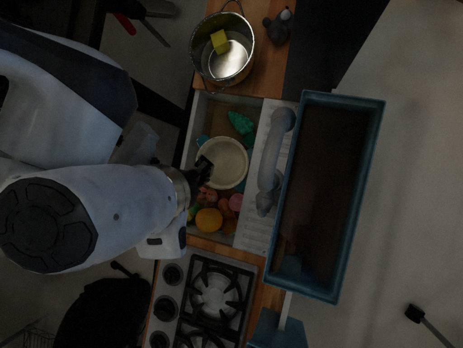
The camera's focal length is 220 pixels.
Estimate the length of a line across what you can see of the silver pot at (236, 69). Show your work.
Actual span ≈ 12.8 cm
Edges: (191, 63), (253, 30)
Apparent span = sqrt((253 - 191)^2 + (63 - 30)^2) = 70 px
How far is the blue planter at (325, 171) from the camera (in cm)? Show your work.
Actual span ≈ 26.5 cm
Edges: (297, 294), (344, 94)
Apparent span = sqrt((344 - 297)^2 + (294 - 94)^2) = 205 px
Distance from the camera = focal length * actual span / apparent span = 220 * 26.5 / 205 = 28.4 cm
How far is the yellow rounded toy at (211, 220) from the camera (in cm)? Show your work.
Actual span ≈ 6.4 cm
Edges: (195, 220), (222, 220)
Apparent span = 222 - 195 = 27 px
Distance from the camera = focal length * actual span / apparent span = 220 * 6.4 / 27 = 52.1 cm
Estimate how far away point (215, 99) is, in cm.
55.3
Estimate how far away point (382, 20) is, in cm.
92.0
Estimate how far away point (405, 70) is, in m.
0.904
